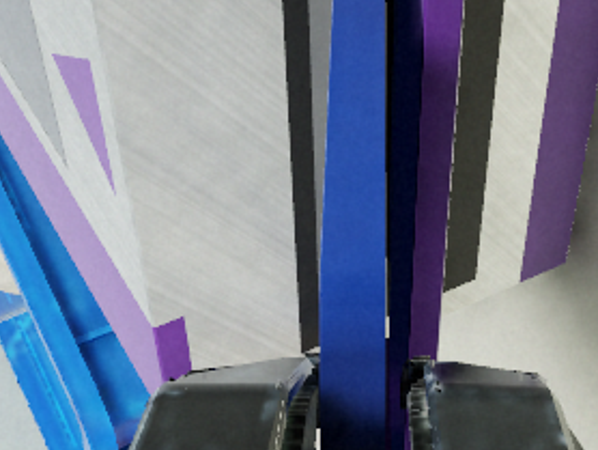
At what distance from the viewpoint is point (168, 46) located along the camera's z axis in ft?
0.506

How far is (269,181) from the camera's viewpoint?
177 millimetres

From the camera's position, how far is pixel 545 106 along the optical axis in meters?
0.196

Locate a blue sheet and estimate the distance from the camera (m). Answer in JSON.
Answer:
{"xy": [351, 436], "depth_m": 0.074}

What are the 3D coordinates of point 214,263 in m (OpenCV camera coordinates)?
(-0.012, 0.006, 0.182)

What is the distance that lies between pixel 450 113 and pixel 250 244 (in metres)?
0.088

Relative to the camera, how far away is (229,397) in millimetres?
62

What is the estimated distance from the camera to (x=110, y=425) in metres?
0.511

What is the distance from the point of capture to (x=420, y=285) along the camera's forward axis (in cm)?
11.2

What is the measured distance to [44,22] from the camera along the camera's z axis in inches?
6.90

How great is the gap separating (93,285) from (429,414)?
0.167 meters

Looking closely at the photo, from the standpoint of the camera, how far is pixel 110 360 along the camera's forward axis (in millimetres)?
528

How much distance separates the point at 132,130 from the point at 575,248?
0.100 meters

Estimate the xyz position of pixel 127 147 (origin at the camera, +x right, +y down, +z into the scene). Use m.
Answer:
(-0.022, -0.010, 0.161)
